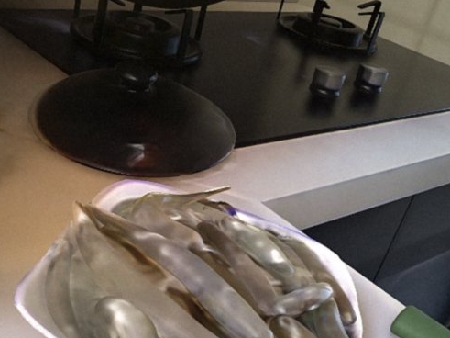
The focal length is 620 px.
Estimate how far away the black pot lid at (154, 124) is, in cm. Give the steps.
Actual size ≈ 19.5 cm
Opposite edges: (35, 95), (234, 144)
Size in the image = √((234 − 35)² + (144 − 95)²) = 205 px
Depth = focal length × actual size ÷ size in the image = 620 × 19.5 ÷ 205 = 59.0 cm
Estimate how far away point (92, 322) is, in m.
0.288
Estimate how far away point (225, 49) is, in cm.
87.9
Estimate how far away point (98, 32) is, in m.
0.742
